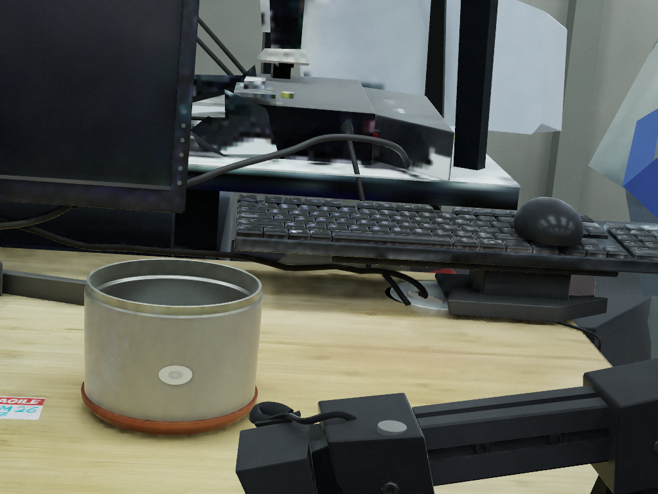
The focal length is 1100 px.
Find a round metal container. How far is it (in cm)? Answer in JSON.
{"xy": [157, 371], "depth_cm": 67.4}
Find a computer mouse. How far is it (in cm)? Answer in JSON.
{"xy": [538, 228], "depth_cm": 96.9}
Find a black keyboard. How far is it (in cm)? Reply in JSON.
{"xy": [460, 234], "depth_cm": 99.1}
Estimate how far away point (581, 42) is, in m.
2.271
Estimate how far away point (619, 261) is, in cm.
97.8
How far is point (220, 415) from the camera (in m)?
0.697
